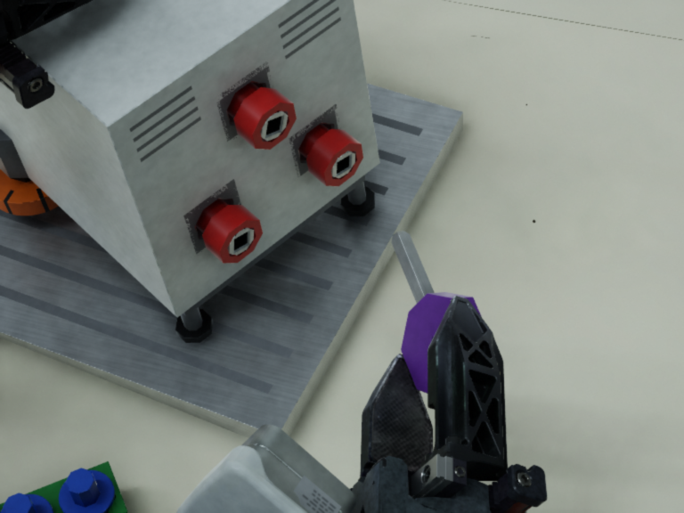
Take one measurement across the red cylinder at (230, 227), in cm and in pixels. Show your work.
True size ≈ 2.4 cm
Edge pixels: (209, 251), (246, 209)
Size in the image = sqrt((246 - 209)^2 + (251 - 209)^2) = 56 px
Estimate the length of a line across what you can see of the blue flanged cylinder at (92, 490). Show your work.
True size ≈ 2.3 cm
Edge pixels: (59, 490), (114, 490)
Size in the image = 114 - 59 = 55 px
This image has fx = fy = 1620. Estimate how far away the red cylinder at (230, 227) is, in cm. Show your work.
Depth = focal length * true size / size in the image = 1620 * 2.4 / 56 = 69.4 cm
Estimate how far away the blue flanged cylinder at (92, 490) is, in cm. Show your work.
Depth = focal length * true size / size in the image = 1620 * 2.3 / 55 = 67.7 cm
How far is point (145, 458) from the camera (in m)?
0.715
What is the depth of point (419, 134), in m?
0.800
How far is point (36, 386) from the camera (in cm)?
73.6
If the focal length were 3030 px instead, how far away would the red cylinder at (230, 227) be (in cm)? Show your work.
Depth = focal length * true size / size in the image = 3030 * 2.4 / 56 = 129.9 cm
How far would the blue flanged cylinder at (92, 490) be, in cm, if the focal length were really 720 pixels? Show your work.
Depth = focal length * true size / size in the image = 720 * 2.3 / 55 = 30.1 cm
